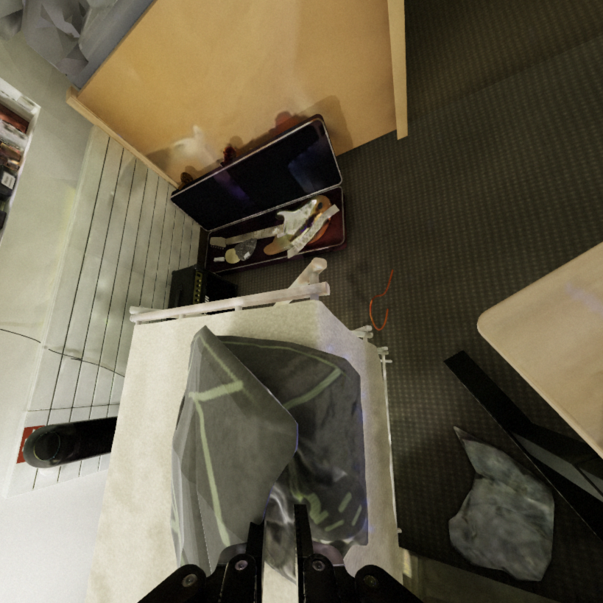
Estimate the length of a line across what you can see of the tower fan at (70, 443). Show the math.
Actual span ≈ 13.9 cm
Edges: (68, 422), (73, 462)
Apparent span = √((73 - 68)² + (462 - 422)²) = 40 px
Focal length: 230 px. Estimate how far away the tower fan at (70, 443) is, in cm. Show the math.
Depth = focal length · actual span / apparent span = 230 · 13.9 / 40 = 79.9 cm
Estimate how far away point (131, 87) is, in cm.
110.8
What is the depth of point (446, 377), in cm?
100.8
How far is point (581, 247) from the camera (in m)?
0.884
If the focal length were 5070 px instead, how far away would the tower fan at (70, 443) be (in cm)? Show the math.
Depth = focal length · actual span / apparent span = 5070 · 13.9 / 40 = 1761.8 cm
